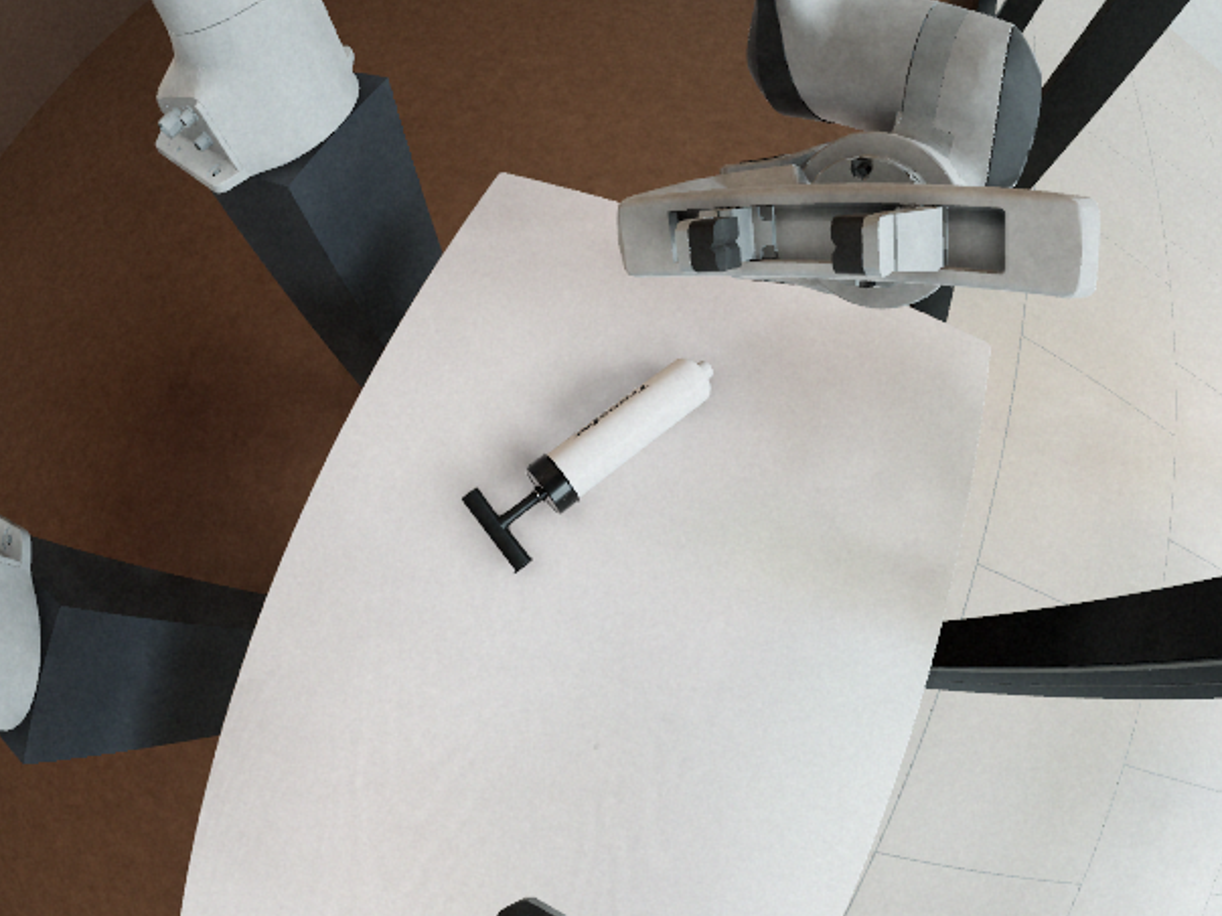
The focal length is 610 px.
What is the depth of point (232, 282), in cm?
120.6
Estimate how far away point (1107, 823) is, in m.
1.10
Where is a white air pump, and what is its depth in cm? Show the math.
Pixel: (576, 465)
Opposite edges: (488, 535), (711, 376)
Apparent span = sqrt((711 - 488)^2 + (535 - 376)^2) = 274 px
True span ≈ 17.8 cm
Depth = focal length * true span / apparent span = 610 * 17.8 / 274 = 39.6 cm
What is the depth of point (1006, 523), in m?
1.28
